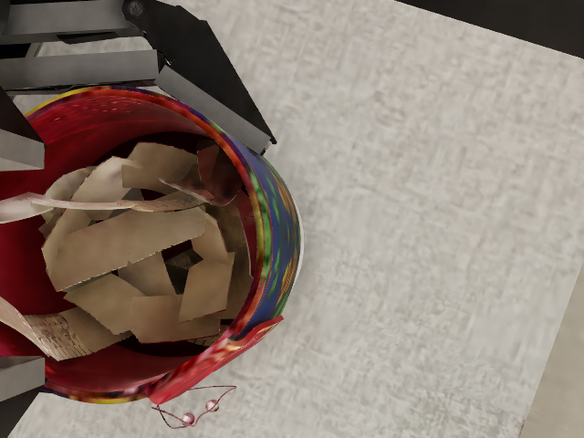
Of the cream measuring tape seen at (142, 284) and the spot at (3, 175), the more distant from the viewpoint is the cream measuring tape seen at (142, 284).
Of the spot at (197, 370) and the spot at (171, 137), nearest the camera position is the spot at (197, 370).
Seen from the camera, the spot at (152, 272) lies at a depth of 21.1 cm.
The range from the camera to the spot at (39, 184) is 20.3 cm.
From the viewpoint of this photo, the spot at (91, 302) is 19.9 cm away.
The distance between the lens and the spot at (166, 13) is 19.0 cm.
The cream measuring tape seen at (142, 284) lies at a distance from the spot at (166, 13) of about 8.1 cm.
Between the spot at (91, 302) and the spot at (39, 184), the distance is 3.9 cm.
